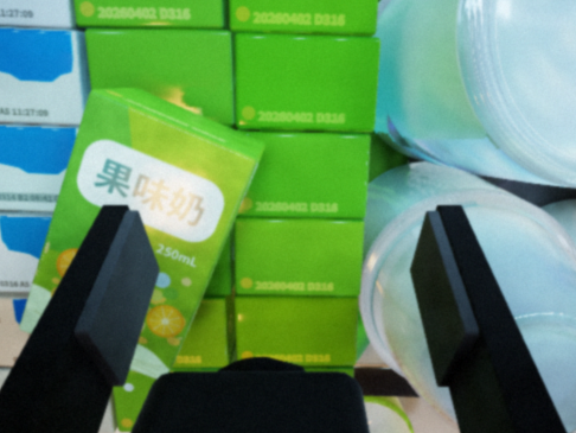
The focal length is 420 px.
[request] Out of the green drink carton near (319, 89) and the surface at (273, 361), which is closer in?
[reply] the surface at (273, 361)
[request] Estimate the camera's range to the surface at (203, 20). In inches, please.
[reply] Approximately 7.1 inches.
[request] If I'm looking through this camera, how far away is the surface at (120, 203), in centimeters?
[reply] It's about 16.3 centimeters away.
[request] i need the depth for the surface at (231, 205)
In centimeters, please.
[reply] It's 16.2 centimeters away.
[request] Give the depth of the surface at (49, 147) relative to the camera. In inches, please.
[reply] Estimated at 7.8 inches.
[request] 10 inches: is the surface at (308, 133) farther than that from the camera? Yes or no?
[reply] no
